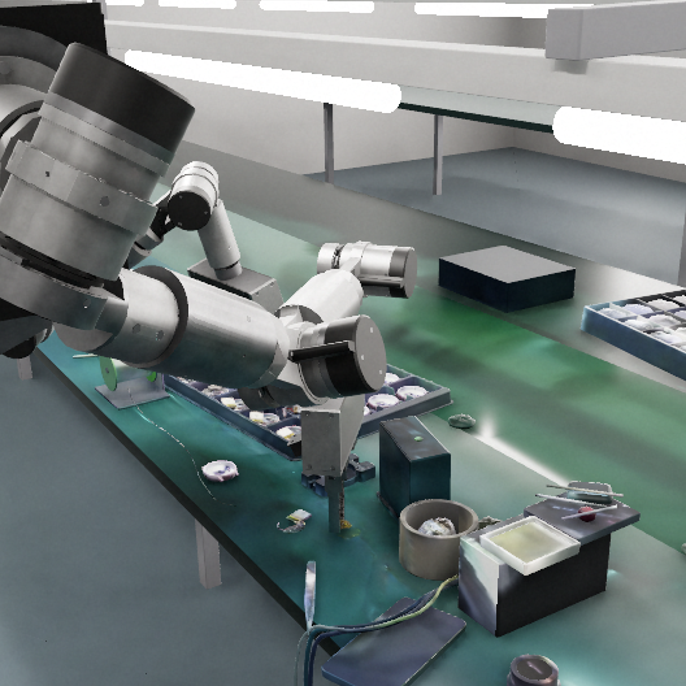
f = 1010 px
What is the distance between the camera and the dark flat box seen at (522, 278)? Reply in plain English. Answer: 196.2 cm.
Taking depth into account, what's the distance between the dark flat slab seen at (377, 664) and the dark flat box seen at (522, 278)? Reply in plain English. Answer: They're about 113.3 cm apart.
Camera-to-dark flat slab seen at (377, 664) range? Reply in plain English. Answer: The depth is 96.1 cm.
